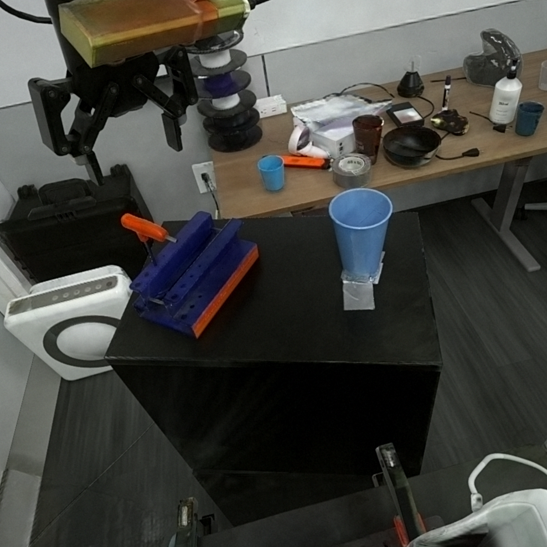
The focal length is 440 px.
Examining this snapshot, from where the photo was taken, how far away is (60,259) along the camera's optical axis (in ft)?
5.713

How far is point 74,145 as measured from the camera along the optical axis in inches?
15.50

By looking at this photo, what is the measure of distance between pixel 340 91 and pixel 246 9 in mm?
1503

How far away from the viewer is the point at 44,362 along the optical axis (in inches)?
75.95

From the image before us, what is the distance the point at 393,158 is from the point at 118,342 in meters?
0.943

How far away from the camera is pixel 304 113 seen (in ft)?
4.767

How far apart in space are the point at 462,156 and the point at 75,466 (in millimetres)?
1657

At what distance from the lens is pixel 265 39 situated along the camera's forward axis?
1.535 meters

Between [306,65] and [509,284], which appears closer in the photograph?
[306,65]

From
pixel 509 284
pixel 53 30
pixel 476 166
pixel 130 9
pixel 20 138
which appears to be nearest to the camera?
pixel 130 9

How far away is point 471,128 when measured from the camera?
1397 millimetres

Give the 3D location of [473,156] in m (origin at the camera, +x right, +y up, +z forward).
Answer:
(0.595, 0.349, 1.288)

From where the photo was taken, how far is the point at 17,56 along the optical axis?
4.763ft

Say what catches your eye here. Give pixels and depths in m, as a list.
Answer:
- small black cone (412, 84): 1.552 m
- large blue cup (361, 248): 0.642 m
- small dark blue cup (524, 121): 1.290 m
- blue metal bracket (187, 282): 0.657 m

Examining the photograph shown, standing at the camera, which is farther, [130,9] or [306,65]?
[306,65]

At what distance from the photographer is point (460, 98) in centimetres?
153.2

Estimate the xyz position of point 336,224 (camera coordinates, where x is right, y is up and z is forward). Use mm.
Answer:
(91, 71, 629)

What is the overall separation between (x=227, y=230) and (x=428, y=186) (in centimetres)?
168.9
